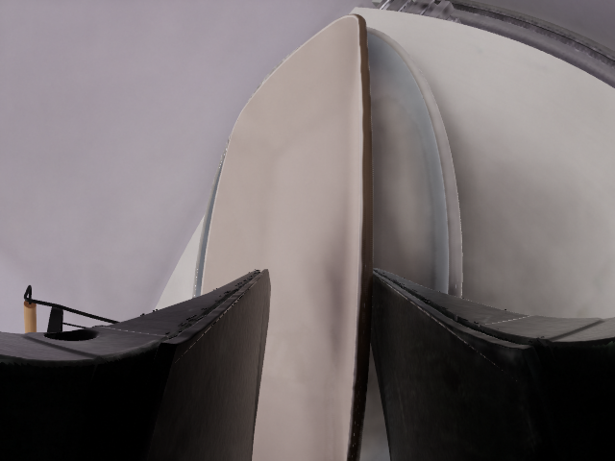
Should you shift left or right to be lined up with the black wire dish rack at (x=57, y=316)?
left
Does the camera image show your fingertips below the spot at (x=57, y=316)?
no
